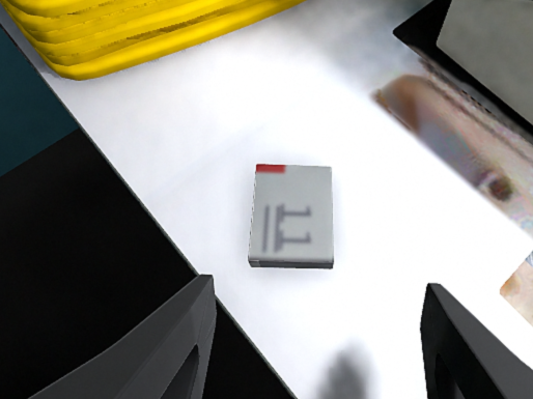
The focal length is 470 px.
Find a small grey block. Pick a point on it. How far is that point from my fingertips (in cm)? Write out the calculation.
Where the fingertips would meet: pixel (319, 300), depth ≈ 10.8 cm
Small grey block: pixel (279, 217), depth ≈ 14.8 cm
Ahead = object depth − fingertip depth = 14.8 − 10.8 = 4.0 cm
Right of the fingertips ≈ -1.3 cm
Down from the fingertips ≈ -1.3 cm
Distance = √(ahead² + right² + down²) = √(4.0² + (-1.3)² + (-1.3)²) = 4.4 cm
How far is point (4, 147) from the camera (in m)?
0.885
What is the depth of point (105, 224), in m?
0.886
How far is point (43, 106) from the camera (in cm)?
88.3
